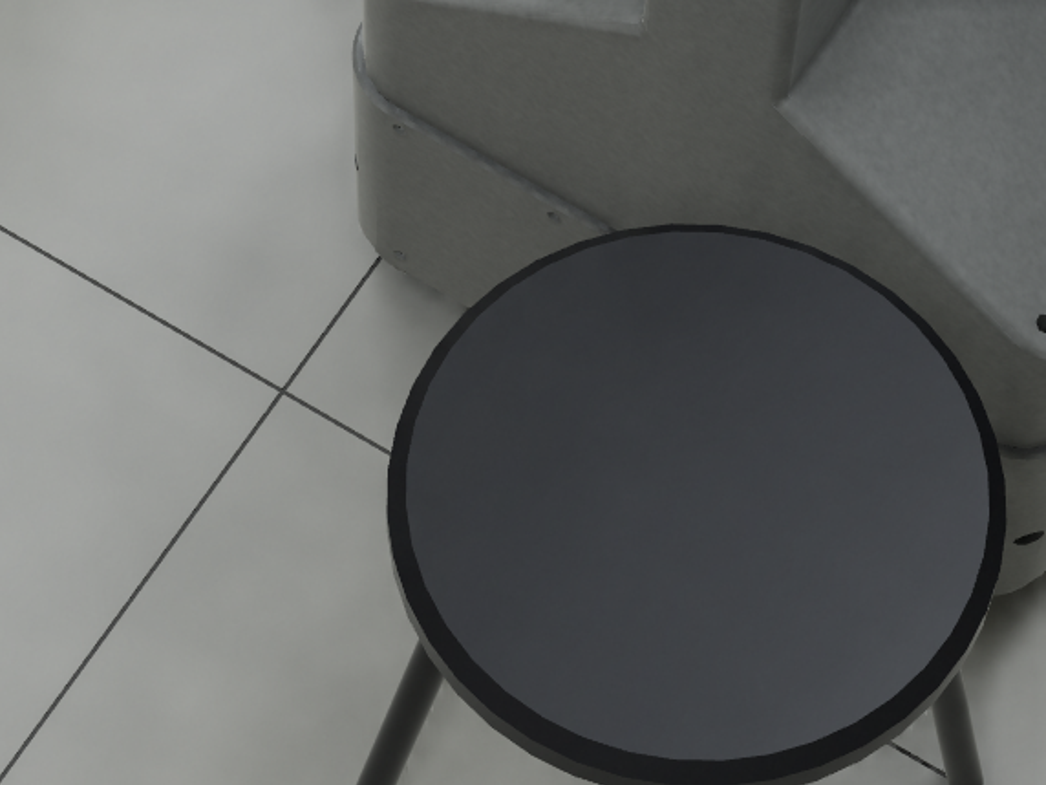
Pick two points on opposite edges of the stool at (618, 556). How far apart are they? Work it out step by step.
True span ≈ 31.1 cm
Opposite edges: (387, 536), (994, 590)
Apparent span = √((994 − 387)² + (590 − 536)²) = 609 px
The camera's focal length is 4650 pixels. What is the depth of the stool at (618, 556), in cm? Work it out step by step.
Depth = focal length × true span / apparent span = 4650 × 31.1 / 609 = 237.5 cm
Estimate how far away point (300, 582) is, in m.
2.877
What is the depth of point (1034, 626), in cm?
286.7
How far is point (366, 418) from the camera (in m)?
2.926
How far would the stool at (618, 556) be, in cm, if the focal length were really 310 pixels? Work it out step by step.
Depth = focal length × true span / apparent span = 310 × 31.1 / 609 = 15.8 cm
